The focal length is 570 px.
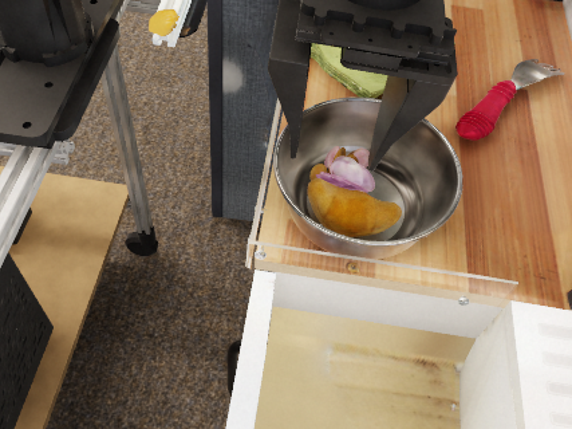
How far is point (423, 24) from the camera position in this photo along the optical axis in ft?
0.96

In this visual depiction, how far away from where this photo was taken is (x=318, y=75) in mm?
470

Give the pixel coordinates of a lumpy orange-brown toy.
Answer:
(334,208)

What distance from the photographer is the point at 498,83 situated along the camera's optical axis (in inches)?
18.23

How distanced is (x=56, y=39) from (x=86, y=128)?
29.40 inches

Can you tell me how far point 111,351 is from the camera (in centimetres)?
86.3

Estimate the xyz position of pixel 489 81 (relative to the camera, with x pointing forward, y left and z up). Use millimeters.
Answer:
(482, -169, 111)

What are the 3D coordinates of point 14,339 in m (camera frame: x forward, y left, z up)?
(0.590, 0.283, -0.130)

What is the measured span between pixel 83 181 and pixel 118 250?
6.84 inches

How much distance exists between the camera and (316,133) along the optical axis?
398mm

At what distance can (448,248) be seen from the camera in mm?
382

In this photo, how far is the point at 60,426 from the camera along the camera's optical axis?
0.80 metres

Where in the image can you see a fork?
[482, 124]

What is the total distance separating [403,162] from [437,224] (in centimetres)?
8.2

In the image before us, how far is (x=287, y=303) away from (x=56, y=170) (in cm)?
78.3

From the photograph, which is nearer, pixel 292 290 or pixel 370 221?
pixel 370 221

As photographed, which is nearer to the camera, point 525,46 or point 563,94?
point 563,94

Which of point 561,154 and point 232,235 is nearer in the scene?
point 561,154

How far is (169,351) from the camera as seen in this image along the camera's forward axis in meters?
0.87
